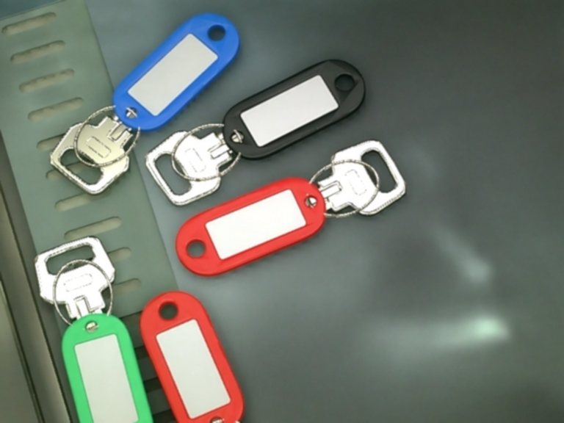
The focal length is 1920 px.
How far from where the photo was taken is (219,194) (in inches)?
24.03

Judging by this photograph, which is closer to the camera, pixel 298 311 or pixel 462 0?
pixel 298 311

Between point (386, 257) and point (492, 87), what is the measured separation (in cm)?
6.8

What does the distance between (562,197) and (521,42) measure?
5.6 centimetres

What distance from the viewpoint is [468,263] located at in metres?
0.597

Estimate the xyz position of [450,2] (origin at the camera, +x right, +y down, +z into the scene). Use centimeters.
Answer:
(5.6, -6.9, 63.2)

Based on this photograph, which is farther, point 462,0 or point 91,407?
point 462,0

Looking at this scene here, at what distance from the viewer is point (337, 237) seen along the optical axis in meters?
0.603

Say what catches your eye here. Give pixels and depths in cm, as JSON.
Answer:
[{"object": "key", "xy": [280, 125], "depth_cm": 61.5}]

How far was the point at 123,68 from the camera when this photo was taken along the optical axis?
62.9 centimetres

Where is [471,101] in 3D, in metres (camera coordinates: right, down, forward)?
(0.061, -0.035, 0.618)

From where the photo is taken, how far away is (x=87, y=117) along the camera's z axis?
62.4cm

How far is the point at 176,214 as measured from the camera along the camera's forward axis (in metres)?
0.609

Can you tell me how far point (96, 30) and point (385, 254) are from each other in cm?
12.4

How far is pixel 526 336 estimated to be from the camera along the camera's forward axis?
58.7 centimetres

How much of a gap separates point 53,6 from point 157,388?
0.138 m

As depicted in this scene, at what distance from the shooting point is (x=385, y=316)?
59.2 centimetres
